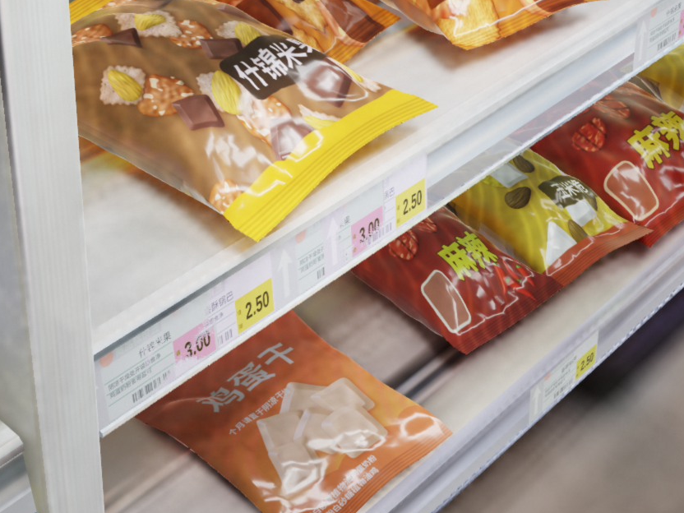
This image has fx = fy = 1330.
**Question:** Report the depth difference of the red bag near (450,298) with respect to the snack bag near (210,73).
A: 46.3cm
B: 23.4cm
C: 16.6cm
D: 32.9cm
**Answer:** D: 32.9cm

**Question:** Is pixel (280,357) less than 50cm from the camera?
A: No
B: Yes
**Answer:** A: No

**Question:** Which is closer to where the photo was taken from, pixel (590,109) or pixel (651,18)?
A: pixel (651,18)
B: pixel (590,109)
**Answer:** A: pixel (651,18)

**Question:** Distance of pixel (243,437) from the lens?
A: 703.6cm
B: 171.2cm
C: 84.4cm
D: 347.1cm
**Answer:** C: 84.4cm

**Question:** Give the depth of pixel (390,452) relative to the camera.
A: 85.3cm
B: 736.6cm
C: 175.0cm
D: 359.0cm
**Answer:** A: 85.3cm

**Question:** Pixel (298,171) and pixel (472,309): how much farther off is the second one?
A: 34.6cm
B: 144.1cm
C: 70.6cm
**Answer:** A: 34.6cm

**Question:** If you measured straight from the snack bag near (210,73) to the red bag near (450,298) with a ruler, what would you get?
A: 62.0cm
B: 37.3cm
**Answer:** B: 37.3cm

